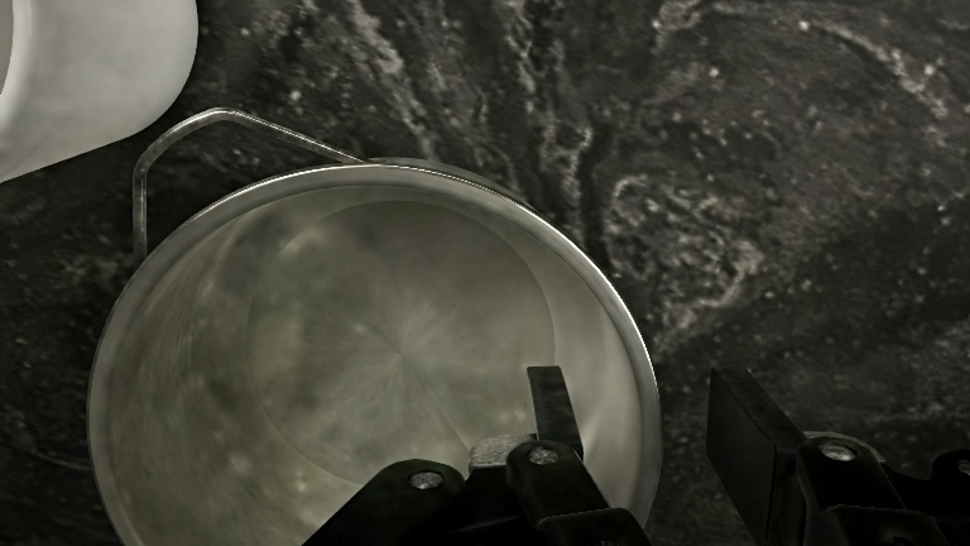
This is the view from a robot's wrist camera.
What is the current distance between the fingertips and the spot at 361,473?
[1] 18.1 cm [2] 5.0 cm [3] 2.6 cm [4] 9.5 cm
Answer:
4
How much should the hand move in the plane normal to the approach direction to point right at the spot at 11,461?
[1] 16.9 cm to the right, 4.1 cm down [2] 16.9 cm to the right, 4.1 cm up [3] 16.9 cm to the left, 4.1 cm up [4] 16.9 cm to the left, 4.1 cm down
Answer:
4
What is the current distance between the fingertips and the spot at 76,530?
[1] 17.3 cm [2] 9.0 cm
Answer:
1
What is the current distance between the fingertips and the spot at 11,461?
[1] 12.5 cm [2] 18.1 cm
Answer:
2
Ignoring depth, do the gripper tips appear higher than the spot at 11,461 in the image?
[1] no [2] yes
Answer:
2
